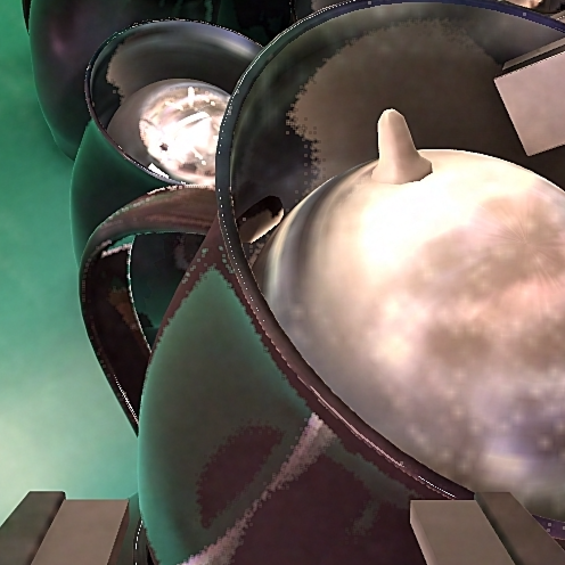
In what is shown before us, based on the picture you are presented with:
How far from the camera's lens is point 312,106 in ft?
0.760

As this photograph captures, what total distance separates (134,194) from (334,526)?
0.376 metres

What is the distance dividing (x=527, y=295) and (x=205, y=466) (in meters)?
0.076

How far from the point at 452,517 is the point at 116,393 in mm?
241

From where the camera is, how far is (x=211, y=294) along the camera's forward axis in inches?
8.01

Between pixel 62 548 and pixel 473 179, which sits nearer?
pixel 62 548

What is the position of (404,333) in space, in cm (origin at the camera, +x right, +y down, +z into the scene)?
(2.3, 1.0, 19.4)

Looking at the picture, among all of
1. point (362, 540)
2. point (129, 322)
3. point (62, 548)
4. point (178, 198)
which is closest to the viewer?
point (62, 548)

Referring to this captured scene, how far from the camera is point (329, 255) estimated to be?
207 millimetres

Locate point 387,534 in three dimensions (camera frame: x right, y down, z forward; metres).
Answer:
(0.020, 0.047, 0.187)

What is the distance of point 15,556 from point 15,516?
0.011m

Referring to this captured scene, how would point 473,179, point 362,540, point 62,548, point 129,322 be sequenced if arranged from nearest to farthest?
point 62,548 → point 362,540 → point 473,179 → point 129,322

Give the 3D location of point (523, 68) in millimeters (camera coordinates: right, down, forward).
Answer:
(54, -48, 231)

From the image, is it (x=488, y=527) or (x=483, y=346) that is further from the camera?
(x=483, y=346)

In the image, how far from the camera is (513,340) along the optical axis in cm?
19.4

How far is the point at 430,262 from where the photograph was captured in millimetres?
199

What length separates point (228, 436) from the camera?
0.204m

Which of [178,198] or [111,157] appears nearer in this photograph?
[178,198]

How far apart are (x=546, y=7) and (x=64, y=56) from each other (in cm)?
35.0

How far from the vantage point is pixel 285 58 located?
8.29 inches

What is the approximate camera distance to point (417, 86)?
0.806ft

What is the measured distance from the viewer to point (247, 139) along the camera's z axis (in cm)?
20.6
